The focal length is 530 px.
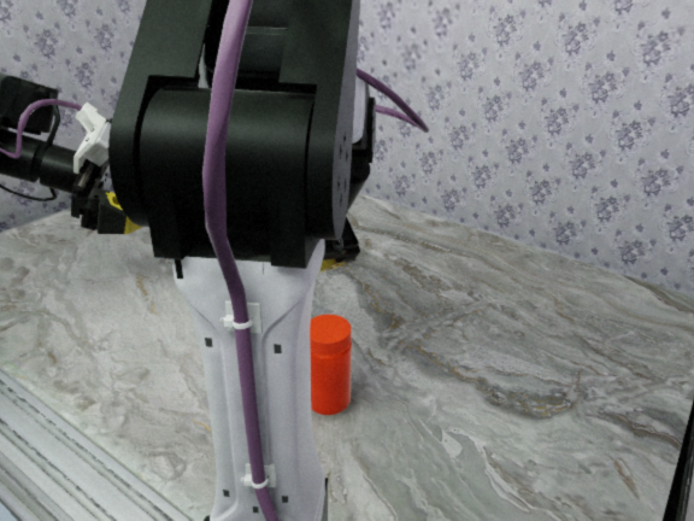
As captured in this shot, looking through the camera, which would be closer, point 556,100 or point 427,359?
point 427,359

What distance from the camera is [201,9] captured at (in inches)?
8.98

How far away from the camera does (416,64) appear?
97.7 centimetres

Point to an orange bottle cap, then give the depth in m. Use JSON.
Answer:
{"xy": [323, 341], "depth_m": 0.556}

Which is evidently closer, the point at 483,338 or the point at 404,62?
the point at 483,338

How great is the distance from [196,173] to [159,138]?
20mm

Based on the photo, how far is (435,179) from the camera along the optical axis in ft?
3.46

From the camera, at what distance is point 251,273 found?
0.23 m

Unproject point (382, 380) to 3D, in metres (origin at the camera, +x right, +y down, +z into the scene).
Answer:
(0.045, 0.151, 0.661)

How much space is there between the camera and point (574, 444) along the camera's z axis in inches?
22.65

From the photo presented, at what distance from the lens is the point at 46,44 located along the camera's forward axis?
100.1 cm

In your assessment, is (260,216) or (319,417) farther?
(319,417)

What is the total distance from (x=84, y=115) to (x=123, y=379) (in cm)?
33.1

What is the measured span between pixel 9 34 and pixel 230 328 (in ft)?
3.21

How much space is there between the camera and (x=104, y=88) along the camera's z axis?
3.654 ft

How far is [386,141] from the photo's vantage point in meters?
1.09

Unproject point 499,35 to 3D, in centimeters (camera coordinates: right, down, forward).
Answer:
(25.6, -37.6, 86.7)

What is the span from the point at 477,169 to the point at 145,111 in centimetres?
84.8
